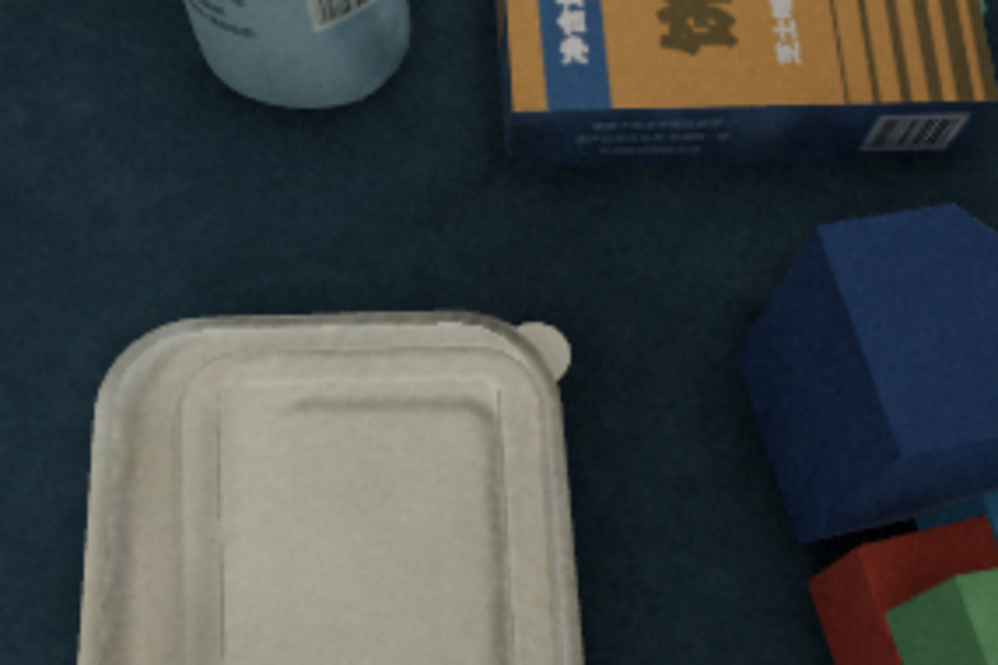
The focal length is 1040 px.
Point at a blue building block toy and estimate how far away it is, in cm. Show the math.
Location: (950, 372)
Edges: (868, 217), (954, 503)
Span in pixels = sqrt((954 - 868)**2 + (503 - 217)**2) = 299 px
True span ~ 7.4 cm
Depth = focal length * true span / span in pixels = 1040 * 7.4 / 299 = 25.7 cm
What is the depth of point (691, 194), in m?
0.340
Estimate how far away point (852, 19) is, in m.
0.325
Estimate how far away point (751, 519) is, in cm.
30.5
